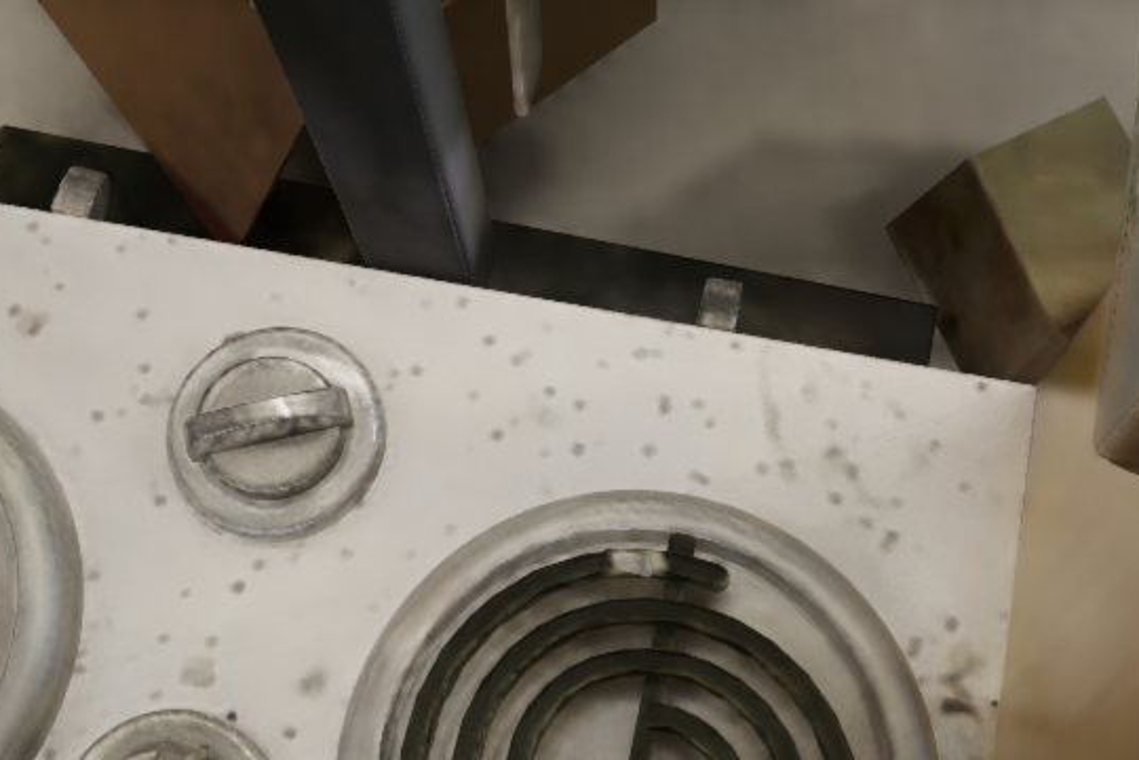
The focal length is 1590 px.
the stove knob at column 264, row 433 width ... 4 centimeters
lens-to-stove knob at column 264, row 433 distance ... 37 centimeters
